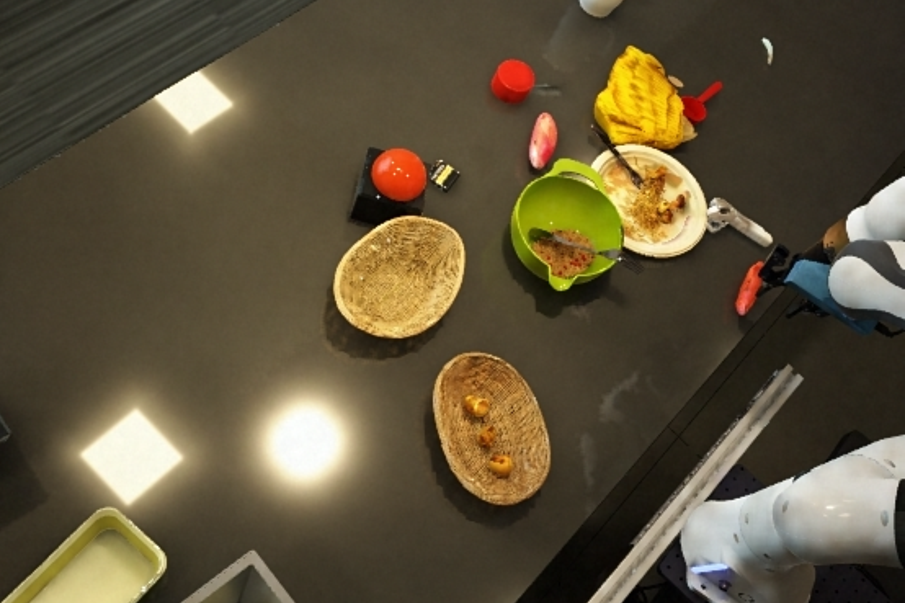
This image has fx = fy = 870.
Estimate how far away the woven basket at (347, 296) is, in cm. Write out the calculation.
Physical span ≈ 17.3 cm
Opposite edges: (349, 250), (452, 301)
Span in the image = √((452 - 349)² + (301 - 250)²) = 115 px
Depth = focal length · physical span / span in the image = 870 · 17.3 / 115 = 130.9 cm
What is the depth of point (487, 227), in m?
1.45
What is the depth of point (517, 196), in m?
1.49
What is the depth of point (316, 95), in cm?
148.3
